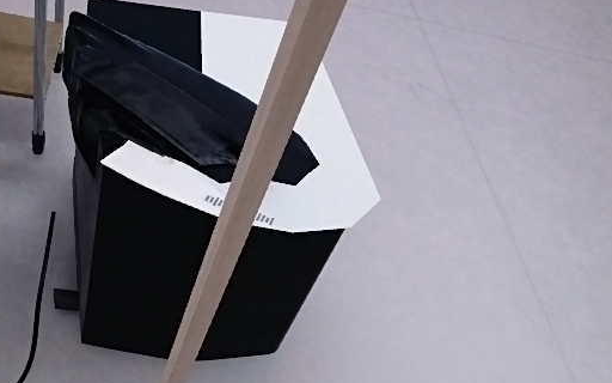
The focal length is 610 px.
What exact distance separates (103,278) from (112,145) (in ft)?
0.89

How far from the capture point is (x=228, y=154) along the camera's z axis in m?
0.86

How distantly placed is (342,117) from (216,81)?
0.22 meters

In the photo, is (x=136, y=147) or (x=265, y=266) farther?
(x=265, y=266)

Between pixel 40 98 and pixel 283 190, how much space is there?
26.73 inches

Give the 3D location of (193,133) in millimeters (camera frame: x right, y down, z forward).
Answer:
(-160, -82, 850)

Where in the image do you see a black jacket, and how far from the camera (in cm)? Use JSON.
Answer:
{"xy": [202, 117], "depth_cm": 87.5}

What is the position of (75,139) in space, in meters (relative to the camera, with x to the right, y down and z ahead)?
(-0.352, -0.079, 0.913)

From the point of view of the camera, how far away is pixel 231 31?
1096 millimetres

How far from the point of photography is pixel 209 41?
105.5 centimetres

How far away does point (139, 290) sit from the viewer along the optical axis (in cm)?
101.6

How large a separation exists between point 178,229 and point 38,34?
0.54 meters

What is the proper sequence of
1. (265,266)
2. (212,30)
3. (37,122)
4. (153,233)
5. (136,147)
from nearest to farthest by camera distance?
(136,147)
(153,233)
(265,266)
(212,30)
(37,122)

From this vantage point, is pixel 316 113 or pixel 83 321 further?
pixel 83 321

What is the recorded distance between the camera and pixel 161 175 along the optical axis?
82.1 cm

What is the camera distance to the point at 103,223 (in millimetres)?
899

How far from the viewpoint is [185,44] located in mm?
1033

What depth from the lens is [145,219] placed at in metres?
0.89
